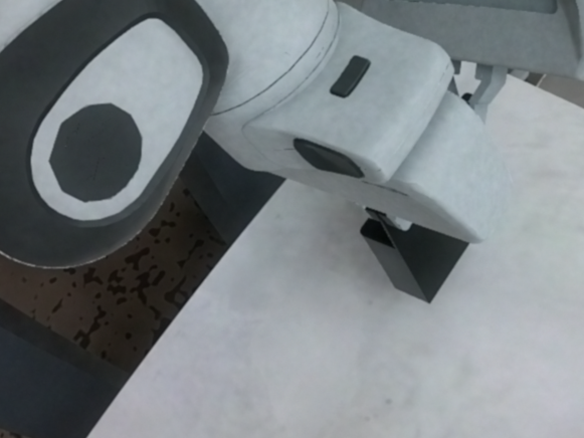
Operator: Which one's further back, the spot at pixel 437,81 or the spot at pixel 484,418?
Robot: spot at pixel 484,418
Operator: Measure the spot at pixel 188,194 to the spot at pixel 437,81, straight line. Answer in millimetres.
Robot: 1374
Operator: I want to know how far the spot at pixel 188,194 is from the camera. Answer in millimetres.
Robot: 1563
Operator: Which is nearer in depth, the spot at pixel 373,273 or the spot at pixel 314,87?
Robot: spot at pixel 314,87
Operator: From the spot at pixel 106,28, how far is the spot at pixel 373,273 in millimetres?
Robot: 389
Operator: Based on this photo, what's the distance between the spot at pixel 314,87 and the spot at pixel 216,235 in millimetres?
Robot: 1258
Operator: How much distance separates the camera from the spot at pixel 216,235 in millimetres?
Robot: 1481
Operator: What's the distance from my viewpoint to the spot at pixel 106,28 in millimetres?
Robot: 170
